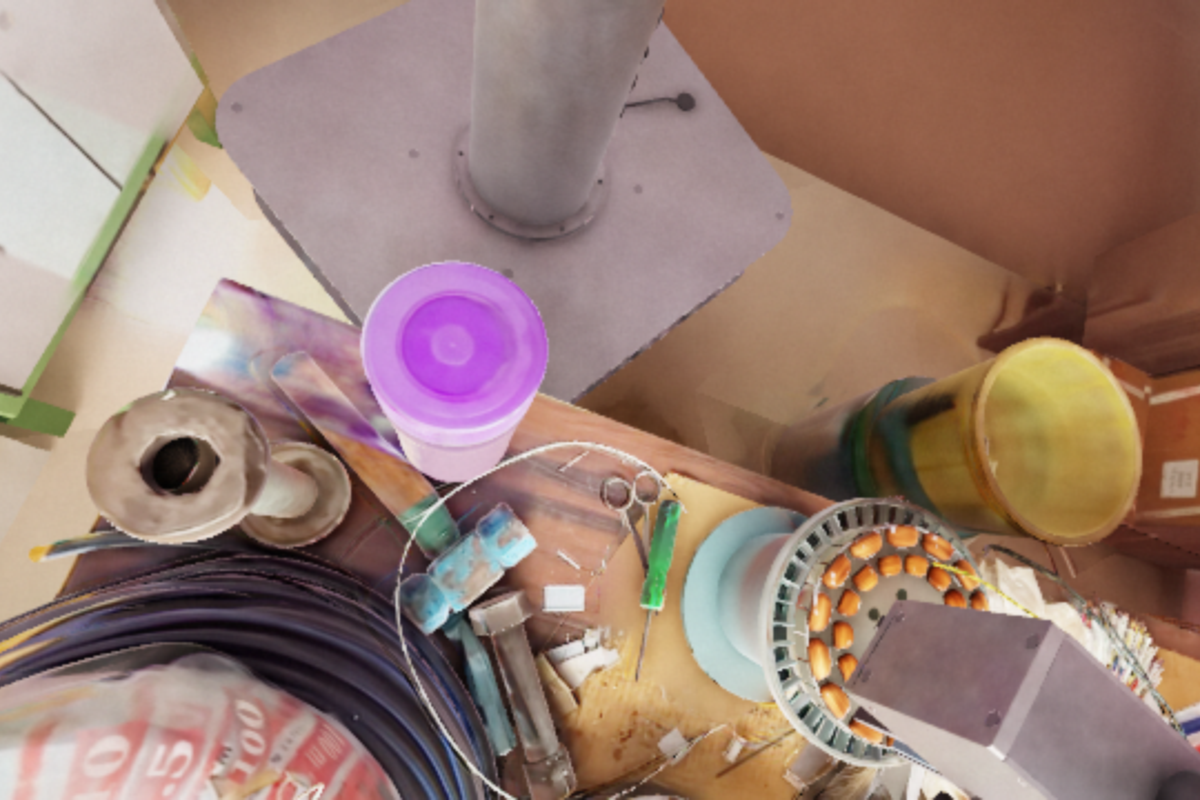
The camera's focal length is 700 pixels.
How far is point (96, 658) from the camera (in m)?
0.352
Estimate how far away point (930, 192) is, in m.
1.665
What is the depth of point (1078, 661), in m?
0.213
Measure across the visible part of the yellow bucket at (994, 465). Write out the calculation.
Actual span ~ 25.4 cm
Opposite edges: (993, 535), (1022, 340)
Span in the image = sqrt((1022 - 993)**2 + (535 - 340)**2) = 197 px
